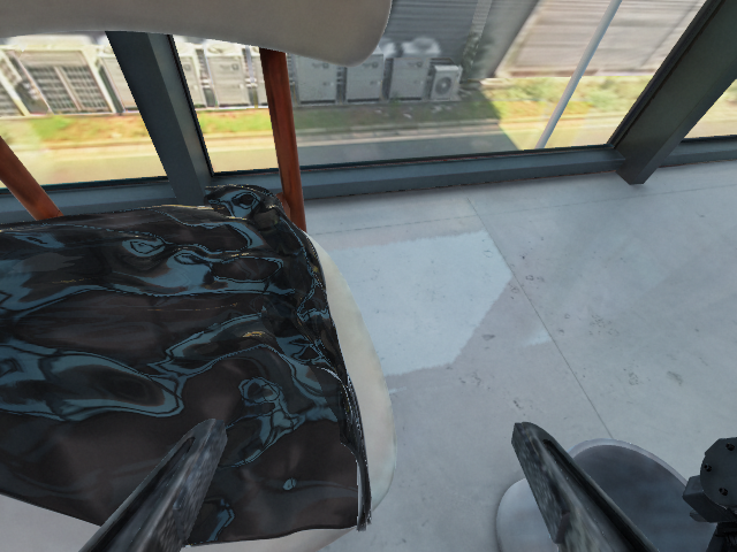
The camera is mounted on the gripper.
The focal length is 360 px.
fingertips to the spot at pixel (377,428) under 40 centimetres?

Yes.

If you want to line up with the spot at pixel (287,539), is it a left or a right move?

Left.

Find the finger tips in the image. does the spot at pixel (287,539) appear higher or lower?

Lower.

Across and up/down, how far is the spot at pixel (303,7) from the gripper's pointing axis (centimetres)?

Left by 5.2 centimetres, then up by 17.9 centimetres.

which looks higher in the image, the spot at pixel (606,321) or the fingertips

The spot at pixel (606,321).

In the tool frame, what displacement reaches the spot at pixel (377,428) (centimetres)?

Right by 0.7 centimetres, then down by 14.6 centimetres, then forward by 14.5 centimetres.

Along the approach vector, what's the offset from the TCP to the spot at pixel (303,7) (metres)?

0.252 metres.

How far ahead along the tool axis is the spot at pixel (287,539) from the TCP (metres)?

0.077 metres.

